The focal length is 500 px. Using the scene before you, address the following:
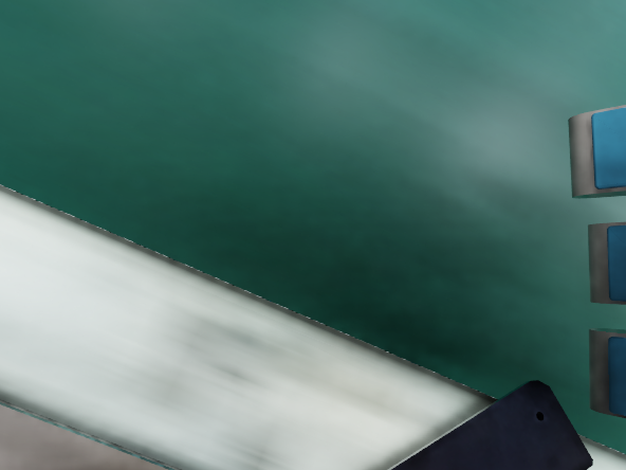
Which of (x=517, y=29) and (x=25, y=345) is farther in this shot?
(x=517, y=29)

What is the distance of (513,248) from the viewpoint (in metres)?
0.211

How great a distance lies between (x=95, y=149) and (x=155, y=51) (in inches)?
2.03

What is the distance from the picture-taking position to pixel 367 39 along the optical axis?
0.236 metres

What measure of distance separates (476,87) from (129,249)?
0.610 ft

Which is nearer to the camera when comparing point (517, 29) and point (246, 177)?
point (246, 177)

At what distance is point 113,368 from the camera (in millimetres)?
121

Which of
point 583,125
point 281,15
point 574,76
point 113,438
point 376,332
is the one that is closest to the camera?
point 113,438

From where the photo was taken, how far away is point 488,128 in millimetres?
235

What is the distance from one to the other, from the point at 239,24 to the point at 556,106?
16.3 cm

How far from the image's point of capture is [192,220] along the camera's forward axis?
17.4 cm

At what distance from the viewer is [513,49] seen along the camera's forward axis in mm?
265

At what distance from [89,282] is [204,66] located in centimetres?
11.1

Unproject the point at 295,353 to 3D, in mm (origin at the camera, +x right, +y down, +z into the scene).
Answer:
(-5, 33, 136)

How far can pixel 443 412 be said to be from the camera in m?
0.142

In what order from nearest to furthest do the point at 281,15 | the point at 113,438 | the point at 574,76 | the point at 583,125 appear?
1. the point at 113,438
2. the point at 583,125
3. the point at 281,15
4. the point at 574,76

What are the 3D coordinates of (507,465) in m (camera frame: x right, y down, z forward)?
(0.053, 0.063, 0.137)

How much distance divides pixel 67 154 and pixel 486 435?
0.161 metres

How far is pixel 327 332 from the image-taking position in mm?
142

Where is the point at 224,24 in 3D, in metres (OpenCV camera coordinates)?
(-0.038, -0.090, 0.214)

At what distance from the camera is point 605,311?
21.2 cm

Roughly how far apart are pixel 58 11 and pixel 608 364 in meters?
0.228

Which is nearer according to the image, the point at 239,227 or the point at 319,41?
the point at 239,227
